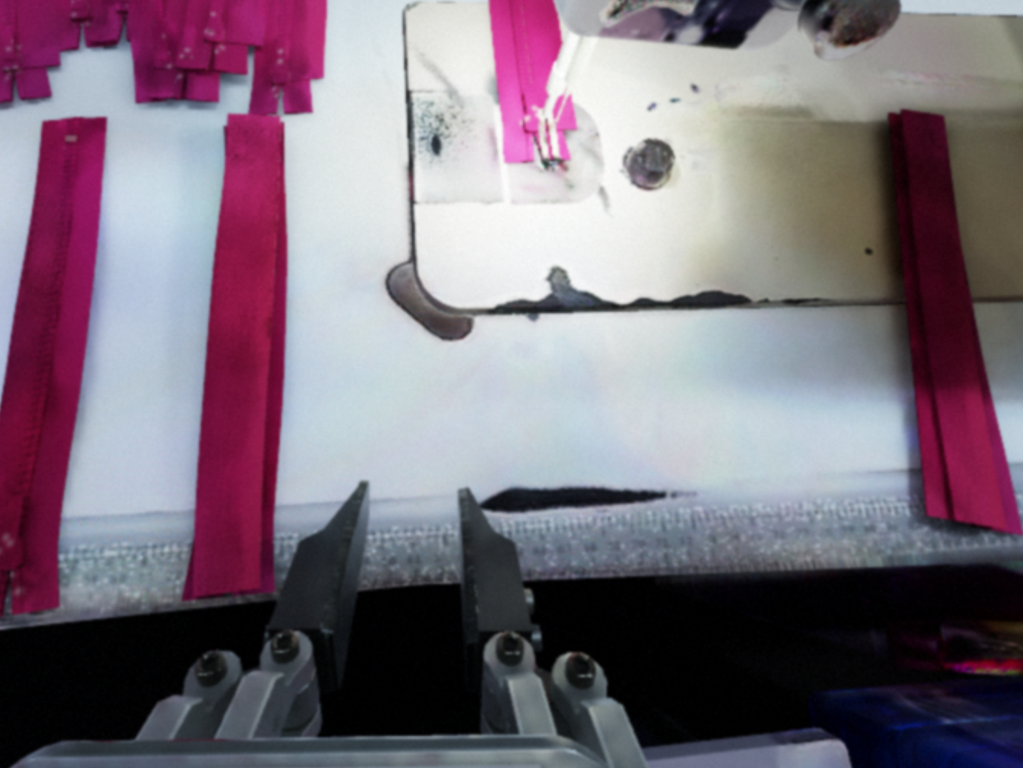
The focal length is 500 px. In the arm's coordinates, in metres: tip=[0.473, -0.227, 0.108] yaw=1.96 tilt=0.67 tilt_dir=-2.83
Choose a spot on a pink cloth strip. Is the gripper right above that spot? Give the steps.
Pink cloth strip: at (947, 304)
Where the gripper would land: (413, 494)
Gap right in the image: about 0.244 m
Gap up in the image: about 0.084 m
Image right, in the arm's axes = (cos(yaw), sin(yaw)) = (cos(1.96), sin(1.96)) = (-0.379, 0.925)
Image up, in the arm's axes = (-sin(yaw), cos(yaw)) = (-0.925, -0.379)
Move = gap right * image right + gap up * image up = 0.244 * (-0.379, 0.925) + 0.084 * (-0.925, -0.379) = (-0.170, 0.194) m
Target = tip + move = (0.473, -0.227) + (-0.170, 0.194) = (0.303, -0.033) m
Length of the move = sqrt((-0.170)^2 + 0.194^2) = 0.258 m
Lined up (within 0.02 m)? 0.258 >= 0.02, so no
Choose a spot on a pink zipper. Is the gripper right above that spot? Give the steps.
Pink zipper: at (70, 146)
Where the gripper would land: (413, 494)
Gap right in the image: about -0.162 m
Gap up in the image: about 0.156 m
Image right, in the arm's axes = (cos(yaw), sin(yaw)) = (cos(1.96), sin(1.96)) = (-0.379, 0.925)
Image up, in the arm's axes = (-sin(yaw), cos(yaw)) = (-0.925, -0.379)
Move = gap right * image right + gap up * image up = -0.162 * (-0.379, 0.925) + 0.156 * (-0.925, -0.379) = (-0.083, -0.209) m
Target = tip + move = (0.473, -0.227) + (-0.083, -0.209) = (0.390, -0.436) m
Length of the move = sqrt((-0.083)^2 + (-0.209)^2) = 0.225 m
Lined up (within 0.02 m)? 0.225 >= 0.02, so no
